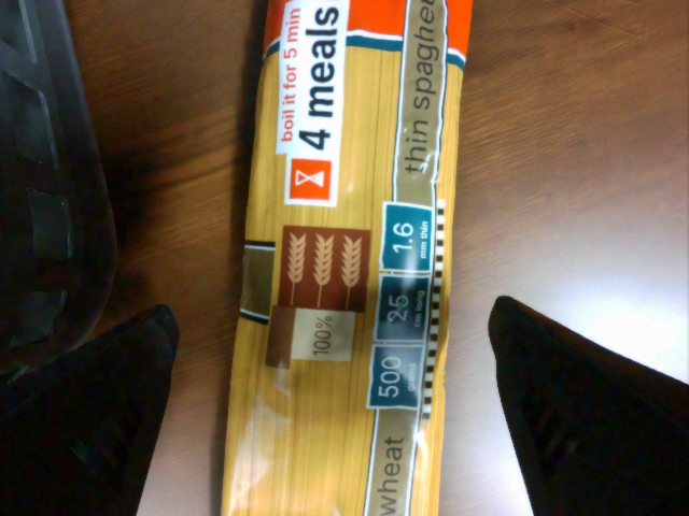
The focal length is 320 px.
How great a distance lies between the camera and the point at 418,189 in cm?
11.4

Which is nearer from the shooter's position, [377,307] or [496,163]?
[377,307]

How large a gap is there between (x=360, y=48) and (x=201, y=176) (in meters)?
0.09

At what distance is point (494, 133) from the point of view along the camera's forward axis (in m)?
0.14

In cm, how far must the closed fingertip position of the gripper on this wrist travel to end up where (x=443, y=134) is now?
7.5

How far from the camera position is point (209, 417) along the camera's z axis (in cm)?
14.2

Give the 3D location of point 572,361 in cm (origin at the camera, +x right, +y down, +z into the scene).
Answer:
(4.5, 2.1, 6.3)

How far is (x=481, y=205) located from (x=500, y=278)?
3.4cm

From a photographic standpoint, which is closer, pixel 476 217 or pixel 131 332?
pixel 131 332

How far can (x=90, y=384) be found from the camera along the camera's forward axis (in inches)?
2.63

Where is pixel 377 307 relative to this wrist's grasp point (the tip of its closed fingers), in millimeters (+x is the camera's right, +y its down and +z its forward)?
(16, -1, 9)

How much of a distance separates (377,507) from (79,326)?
0.12 metres

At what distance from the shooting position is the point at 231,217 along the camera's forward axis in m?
0.15

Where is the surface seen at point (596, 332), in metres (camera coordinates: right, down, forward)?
(0.110, 0.033, 0.139)

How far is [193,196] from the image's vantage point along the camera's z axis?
14.7cm

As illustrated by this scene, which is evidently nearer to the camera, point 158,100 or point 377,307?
point 377,307

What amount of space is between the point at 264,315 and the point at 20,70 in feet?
0.34

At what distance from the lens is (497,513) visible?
0.14 metres

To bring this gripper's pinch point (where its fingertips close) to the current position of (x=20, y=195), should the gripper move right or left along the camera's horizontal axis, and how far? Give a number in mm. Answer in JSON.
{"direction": "left", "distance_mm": 82}

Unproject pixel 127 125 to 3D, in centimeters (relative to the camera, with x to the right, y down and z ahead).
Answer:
(-10.2, -6.3, 14.9)

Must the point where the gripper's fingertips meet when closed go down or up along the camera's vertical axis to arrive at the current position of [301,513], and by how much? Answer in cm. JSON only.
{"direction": "down", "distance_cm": 7.9}

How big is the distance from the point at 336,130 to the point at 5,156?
92 millimetres

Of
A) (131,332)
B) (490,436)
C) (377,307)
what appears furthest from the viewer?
(490,436)

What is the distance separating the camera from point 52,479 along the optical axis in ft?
0.19

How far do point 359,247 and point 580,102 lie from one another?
12.6cm

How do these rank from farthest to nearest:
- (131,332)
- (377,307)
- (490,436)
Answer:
(490,436)
(377,307)
(131,332)

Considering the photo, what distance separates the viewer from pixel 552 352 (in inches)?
2.72
